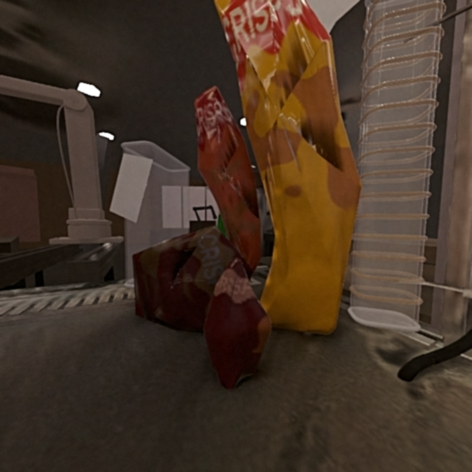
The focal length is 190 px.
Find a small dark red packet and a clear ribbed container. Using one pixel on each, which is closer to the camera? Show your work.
Small dark red packet: at (240, 335), depth ≈ 8.4 cm
Clear ribbed container: at (394, 144), depth ≈ 12.3 cm
Compare the depths: 8.4 < 12.3
Answer: small dark red packet
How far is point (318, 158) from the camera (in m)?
0.114
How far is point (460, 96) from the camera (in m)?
0.115
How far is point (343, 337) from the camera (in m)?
0.127
